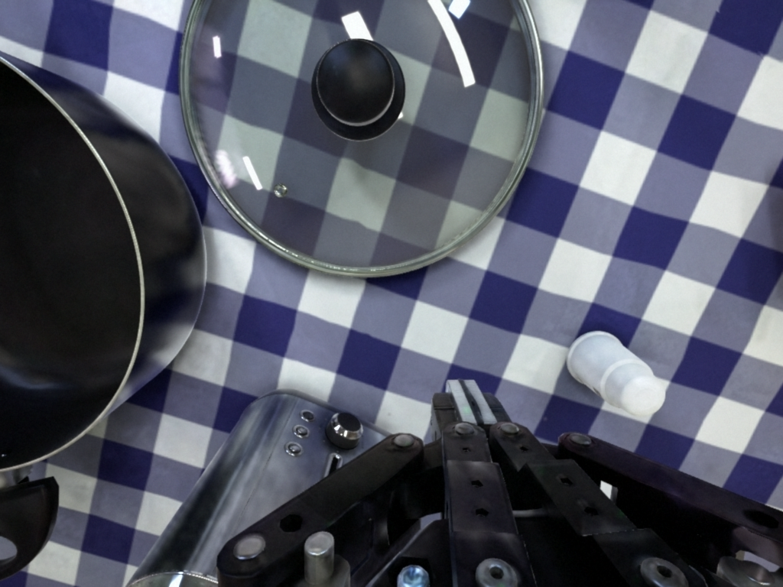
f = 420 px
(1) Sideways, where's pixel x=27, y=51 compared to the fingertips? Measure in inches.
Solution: For pixel x=27, y=51: 10.9 in left.
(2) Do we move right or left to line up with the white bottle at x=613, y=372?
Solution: Confirmed: right.
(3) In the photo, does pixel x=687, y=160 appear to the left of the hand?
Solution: nope
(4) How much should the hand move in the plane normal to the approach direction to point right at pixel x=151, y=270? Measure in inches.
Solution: Go 6.1 in left and 1.7 in up.
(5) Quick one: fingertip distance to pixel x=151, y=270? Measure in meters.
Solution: About 0.176 m from pixel x=151, y=270.
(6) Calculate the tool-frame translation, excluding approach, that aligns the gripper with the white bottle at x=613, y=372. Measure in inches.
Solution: You'd move 4.9 in right and 1.3 in down.
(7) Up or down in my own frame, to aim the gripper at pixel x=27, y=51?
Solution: It's up in the gripper's frame.
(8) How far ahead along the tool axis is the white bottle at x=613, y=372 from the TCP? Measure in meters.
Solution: It's 0.110 m.
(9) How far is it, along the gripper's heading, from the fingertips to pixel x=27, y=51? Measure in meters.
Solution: Still 0.171 m.
